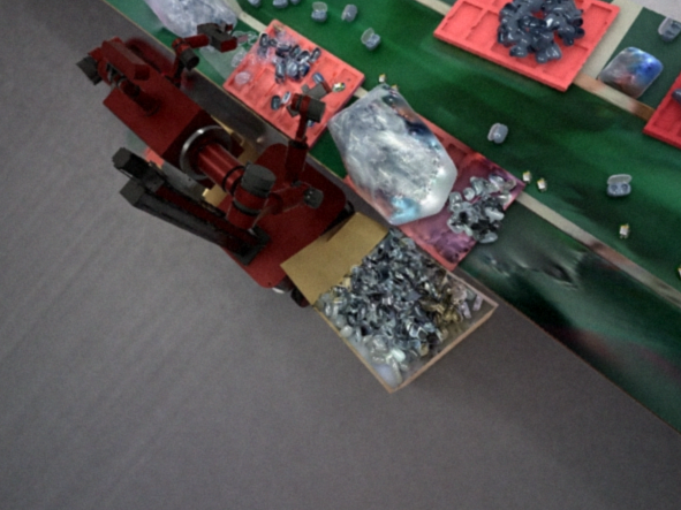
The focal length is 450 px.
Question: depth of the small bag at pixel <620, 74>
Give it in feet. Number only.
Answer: 4.9

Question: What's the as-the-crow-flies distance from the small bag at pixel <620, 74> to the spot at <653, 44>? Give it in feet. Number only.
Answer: 0.7

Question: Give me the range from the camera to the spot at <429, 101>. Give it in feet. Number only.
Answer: 5.6

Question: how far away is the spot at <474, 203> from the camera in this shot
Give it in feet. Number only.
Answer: 5.0

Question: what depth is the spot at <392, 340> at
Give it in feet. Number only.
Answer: 5.8

